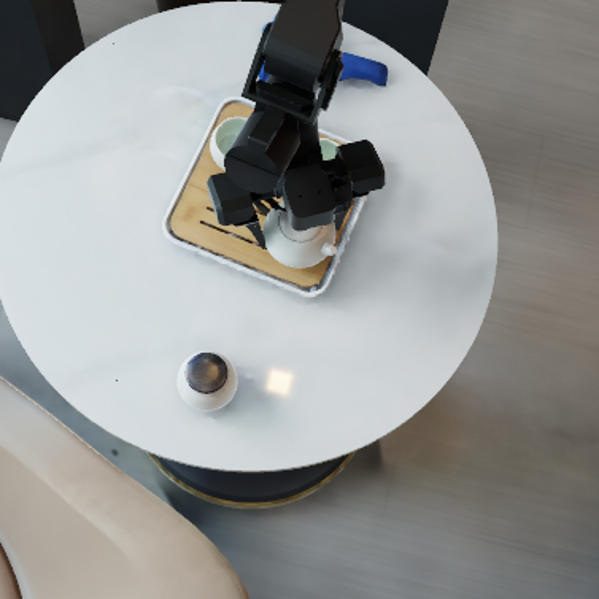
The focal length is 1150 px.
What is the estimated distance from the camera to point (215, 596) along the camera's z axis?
1151 mm

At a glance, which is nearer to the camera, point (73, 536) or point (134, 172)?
point (73, 536)

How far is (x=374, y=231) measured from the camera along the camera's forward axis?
1.393 m

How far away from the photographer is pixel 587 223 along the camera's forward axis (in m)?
2.234

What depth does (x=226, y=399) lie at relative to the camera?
1.279 meters

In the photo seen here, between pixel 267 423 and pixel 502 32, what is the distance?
1.339 meters

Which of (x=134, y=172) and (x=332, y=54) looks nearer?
(x=332, y=54)

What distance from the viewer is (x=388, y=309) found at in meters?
1.360

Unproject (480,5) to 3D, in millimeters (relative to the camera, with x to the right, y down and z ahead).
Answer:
(370, -596, 2387)

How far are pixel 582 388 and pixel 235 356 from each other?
39.13 inches

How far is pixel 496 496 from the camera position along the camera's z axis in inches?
80.37

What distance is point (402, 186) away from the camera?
4.641 feet

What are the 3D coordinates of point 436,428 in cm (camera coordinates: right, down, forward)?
(24.8, 23.4, 208.0)

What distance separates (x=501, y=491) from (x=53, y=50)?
109.2cm

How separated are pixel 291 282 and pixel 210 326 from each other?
107 mm

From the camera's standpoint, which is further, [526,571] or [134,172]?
[526,571]

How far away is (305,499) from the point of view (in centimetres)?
202.4
